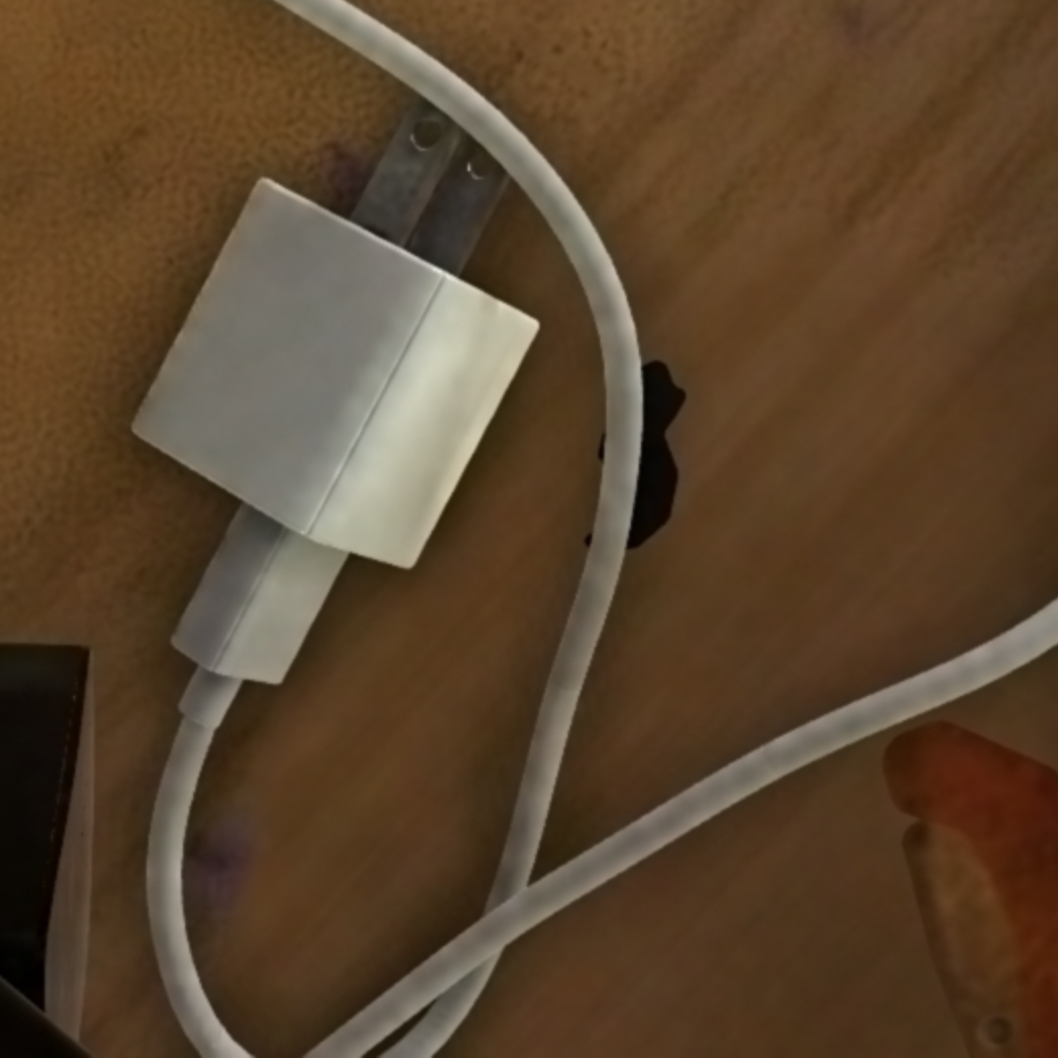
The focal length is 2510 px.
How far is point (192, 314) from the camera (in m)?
0.25
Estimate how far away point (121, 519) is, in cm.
27.1
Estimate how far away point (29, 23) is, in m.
0.27
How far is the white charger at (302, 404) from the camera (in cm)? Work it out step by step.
Real size ≈ 3.2 cm
Edges: (177, 338), (455, 485)
Size in the image = √((455 - 177)² + (485 - 338)²) = 314 px
Depth = focal length · real size / size in the image = 2510 · 3.2 / 314 = 25.6 cm
